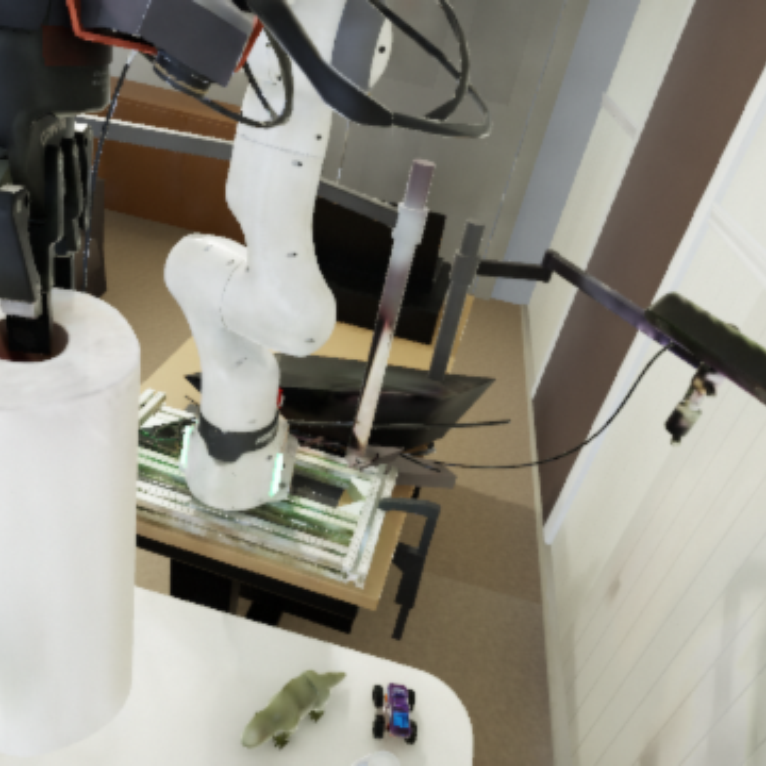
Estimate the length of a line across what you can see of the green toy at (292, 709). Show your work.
Actual span ≈ 15.1 cm
Opposite edges: (246, 748), (340, 670)
Span in the image = √((340 − 246)² + (748 − 670)²) = 122 px
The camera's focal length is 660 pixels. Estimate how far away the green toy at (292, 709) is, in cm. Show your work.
Depth = focal length × actual span / span in the image = 660 × 15.1 / 122 = 81.7 cm
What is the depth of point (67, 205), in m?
0.35
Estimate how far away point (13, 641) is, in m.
0.37
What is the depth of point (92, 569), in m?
0.37
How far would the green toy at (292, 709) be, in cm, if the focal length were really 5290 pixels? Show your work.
Depth = focal length × actual span / span in the image = 5290 × 15.1 / 122 = 654.7 cm
